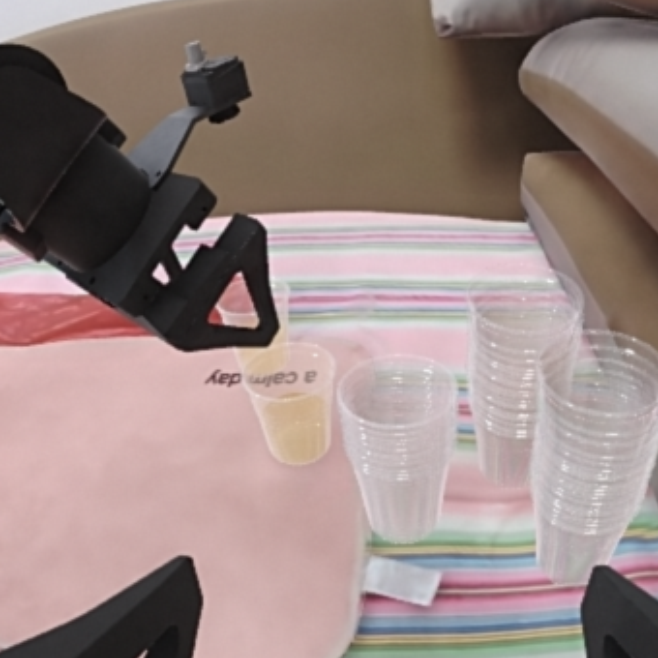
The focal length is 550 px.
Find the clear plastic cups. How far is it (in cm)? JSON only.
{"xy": [370, 424], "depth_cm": 27.6}
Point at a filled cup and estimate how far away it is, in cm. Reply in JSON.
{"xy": [295, 409], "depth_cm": 35.7}
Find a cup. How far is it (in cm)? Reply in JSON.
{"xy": [645, 364], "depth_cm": 25.5}
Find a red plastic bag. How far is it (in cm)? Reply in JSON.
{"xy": [2, 328], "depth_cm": 55.5}
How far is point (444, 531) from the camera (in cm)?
35.7
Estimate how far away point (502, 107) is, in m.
0.737
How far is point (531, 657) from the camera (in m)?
0.279
